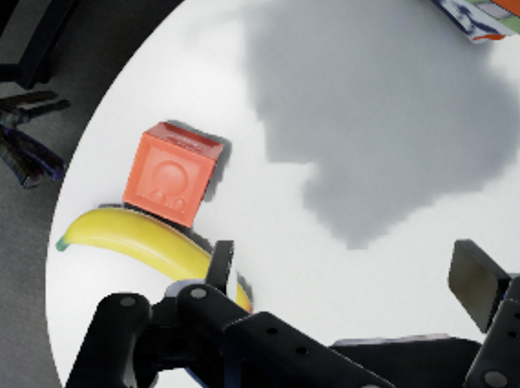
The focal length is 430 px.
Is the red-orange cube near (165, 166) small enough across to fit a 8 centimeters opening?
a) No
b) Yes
b)
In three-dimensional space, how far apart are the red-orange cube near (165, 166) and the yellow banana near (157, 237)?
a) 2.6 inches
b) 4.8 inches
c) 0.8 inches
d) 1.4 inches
a)
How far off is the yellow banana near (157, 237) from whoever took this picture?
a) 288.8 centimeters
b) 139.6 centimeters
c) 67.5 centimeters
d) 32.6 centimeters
d)
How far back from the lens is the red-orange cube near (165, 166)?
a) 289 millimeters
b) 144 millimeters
a)
